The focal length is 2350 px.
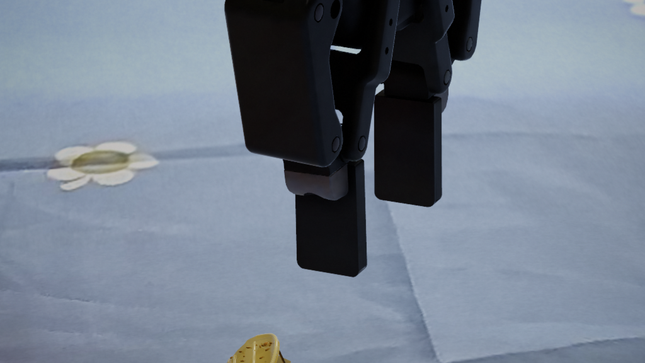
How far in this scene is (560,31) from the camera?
1169 mm

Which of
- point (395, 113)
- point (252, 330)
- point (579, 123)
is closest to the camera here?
point (395, 113)

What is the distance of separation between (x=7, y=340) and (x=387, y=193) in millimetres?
174

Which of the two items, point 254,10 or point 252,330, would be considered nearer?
point 254,10

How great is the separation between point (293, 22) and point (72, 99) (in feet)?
1.440

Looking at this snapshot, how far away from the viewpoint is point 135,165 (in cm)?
102.3

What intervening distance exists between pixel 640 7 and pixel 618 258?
0.993ft

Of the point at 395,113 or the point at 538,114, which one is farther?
the point at 538,114

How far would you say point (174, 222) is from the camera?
966 mm

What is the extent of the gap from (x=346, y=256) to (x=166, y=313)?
0.174m

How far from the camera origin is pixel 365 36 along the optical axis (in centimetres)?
71.3

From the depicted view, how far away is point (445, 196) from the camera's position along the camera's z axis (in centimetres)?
97.7

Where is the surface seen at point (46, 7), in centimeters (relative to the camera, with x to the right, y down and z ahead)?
(-14.2, -8.9, 120.3)

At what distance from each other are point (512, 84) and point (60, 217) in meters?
0.242

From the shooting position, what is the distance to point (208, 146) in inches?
40.95

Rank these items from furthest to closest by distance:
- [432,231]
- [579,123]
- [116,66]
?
[116,66]
[579,123]
[432,231]

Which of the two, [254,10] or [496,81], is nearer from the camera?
[254,10]

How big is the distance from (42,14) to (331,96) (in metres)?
0.523

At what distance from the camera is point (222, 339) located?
87.6 cm

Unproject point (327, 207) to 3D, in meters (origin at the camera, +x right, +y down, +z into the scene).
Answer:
(0.001, 0.008, 0.734)

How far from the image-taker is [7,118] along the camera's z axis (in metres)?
1.081

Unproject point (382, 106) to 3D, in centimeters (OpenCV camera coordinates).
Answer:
(2.0, -2.5, 78.2)

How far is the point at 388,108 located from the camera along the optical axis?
781 mm
